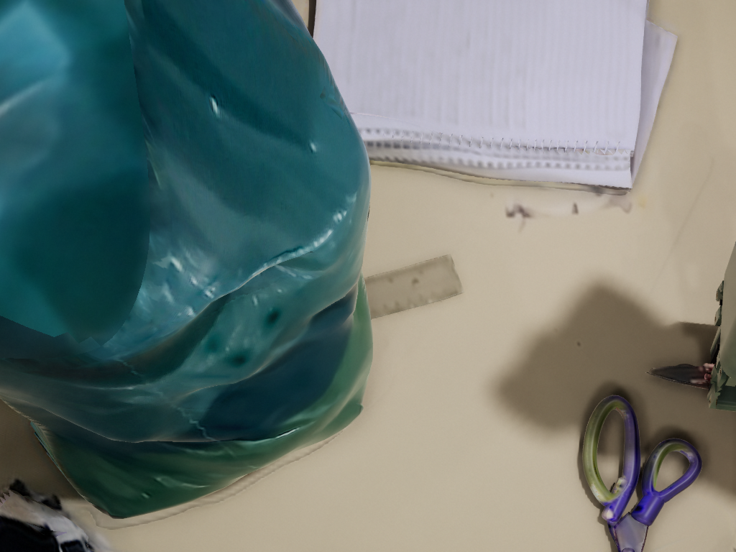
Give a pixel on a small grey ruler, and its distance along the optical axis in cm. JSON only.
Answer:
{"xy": [428, 281], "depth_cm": 122.3}

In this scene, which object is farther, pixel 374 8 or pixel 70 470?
pixel 374 8

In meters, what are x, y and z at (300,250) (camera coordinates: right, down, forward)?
(-0.043, -0.016, 0.966)

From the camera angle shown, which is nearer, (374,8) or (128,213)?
(128,213)

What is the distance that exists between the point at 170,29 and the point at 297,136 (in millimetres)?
114

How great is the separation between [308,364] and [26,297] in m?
0.219

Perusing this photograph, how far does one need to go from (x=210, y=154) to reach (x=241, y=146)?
0.079 ft

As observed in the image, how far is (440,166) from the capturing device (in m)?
1.255

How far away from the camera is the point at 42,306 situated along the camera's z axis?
93.1 cm

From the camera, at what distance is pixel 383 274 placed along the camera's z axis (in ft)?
4.024

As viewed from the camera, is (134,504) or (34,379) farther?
(134,504)

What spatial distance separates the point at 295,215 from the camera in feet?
3.199

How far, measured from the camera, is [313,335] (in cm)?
105.4

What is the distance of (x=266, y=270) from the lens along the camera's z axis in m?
1.001

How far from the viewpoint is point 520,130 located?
49.40 inches

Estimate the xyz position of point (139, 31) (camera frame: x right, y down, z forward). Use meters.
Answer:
(-0.153, -0.165, 1.017)

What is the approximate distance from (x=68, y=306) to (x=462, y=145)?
0.437 metres

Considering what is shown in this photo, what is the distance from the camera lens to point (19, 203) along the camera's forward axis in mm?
955
